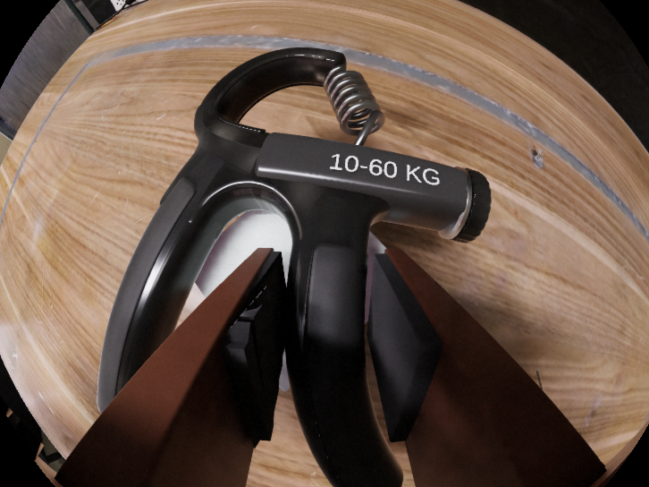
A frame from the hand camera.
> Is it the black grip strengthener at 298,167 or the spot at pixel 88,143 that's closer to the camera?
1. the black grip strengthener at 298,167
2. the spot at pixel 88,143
1
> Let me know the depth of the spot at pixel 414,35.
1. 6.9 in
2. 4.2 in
1
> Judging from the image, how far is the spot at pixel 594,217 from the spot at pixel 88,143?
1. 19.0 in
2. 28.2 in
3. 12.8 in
1
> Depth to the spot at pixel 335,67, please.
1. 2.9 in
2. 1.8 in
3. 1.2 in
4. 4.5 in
1
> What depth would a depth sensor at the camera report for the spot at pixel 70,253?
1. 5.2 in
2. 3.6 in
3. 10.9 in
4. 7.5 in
1
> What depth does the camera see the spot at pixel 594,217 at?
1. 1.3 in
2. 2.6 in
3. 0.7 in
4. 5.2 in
4
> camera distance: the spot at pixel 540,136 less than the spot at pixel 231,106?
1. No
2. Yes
1
